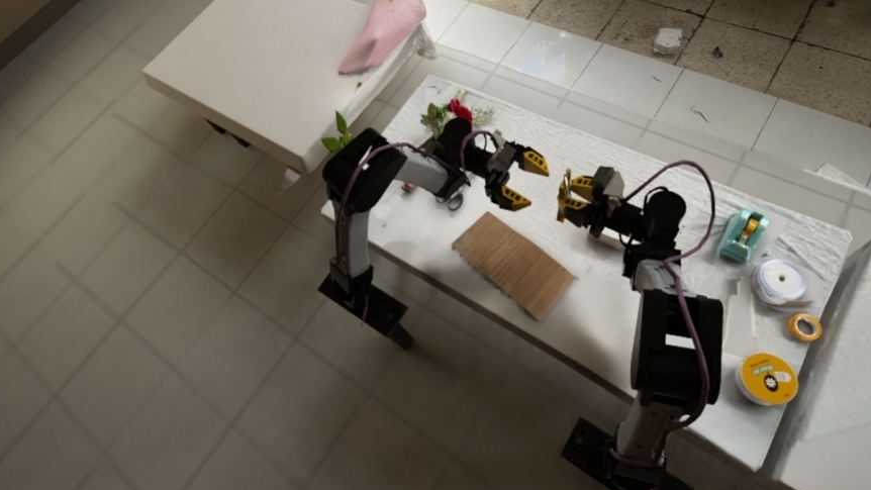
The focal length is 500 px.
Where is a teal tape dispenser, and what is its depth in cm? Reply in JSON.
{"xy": [742, 248], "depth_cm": 100.2}
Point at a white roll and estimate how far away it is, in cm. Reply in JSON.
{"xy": [778, 274], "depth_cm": 97.6}
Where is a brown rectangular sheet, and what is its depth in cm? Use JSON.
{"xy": [517, 267], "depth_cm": 110.4}
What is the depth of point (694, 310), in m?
0.628
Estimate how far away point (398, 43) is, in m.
1.564
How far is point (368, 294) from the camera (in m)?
1.095
